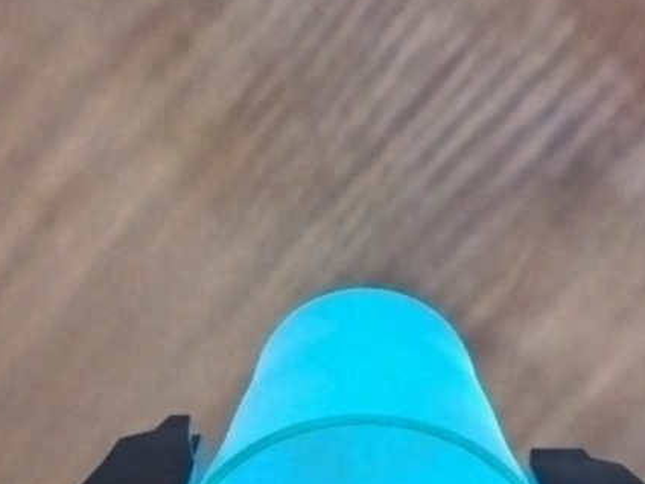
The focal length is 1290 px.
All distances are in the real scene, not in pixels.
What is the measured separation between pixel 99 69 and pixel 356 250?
1.92 inches

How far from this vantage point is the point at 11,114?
0.653ft

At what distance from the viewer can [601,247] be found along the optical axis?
7.99 inches

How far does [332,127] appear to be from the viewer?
0.650 feet

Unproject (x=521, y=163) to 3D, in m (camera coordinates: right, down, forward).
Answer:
(0.031, -0.012, 0.199)

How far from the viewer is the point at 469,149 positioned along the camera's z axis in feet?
0.65

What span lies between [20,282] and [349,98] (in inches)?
2.41

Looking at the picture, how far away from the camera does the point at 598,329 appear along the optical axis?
20.8 cm

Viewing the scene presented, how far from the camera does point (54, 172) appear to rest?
20.2cm

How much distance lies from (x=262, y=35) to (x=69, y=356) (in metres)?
0.06

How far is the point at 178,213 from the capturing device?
0.668 feet

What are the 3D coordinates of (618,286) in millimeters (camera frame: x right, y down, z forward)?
(47, 7, 205)

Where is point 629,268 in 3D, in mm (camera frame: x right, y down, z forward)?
(49, 4, 204)

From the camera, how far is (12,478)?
8.70 inches

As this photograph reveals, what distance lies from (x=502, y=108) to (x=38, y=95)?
71 mm

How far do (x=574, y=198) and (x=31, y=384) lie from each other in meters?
0.09

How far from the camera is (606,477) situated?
14.9 centimetres
